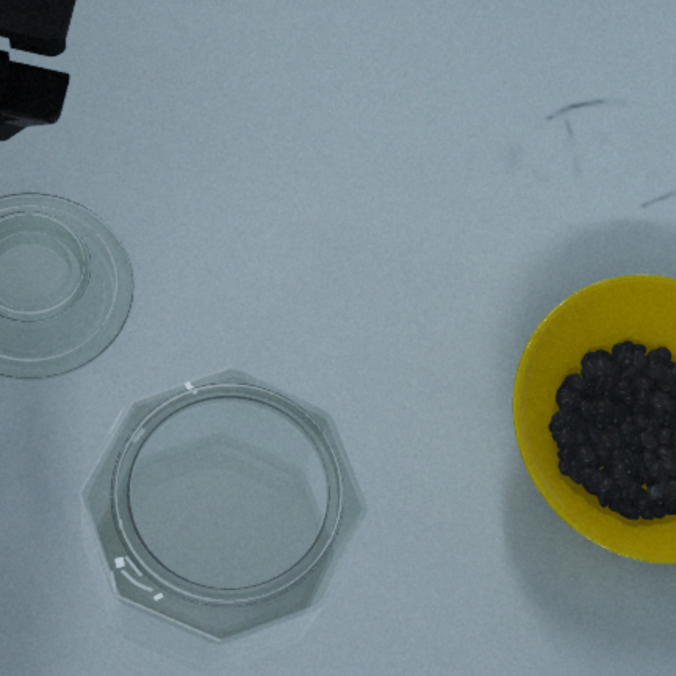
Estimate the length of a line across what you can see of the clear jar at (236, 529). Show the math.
Actual span ≈ 11.2 cm
Endpoints: (95, 464), (337, 577)
Span in the image = √((337 − 95)² + (577 − 464)²) = 267 px
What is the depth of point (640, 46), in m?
0.957
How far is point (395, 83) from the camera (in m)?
0.909
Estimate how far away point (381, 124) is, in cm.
89.9
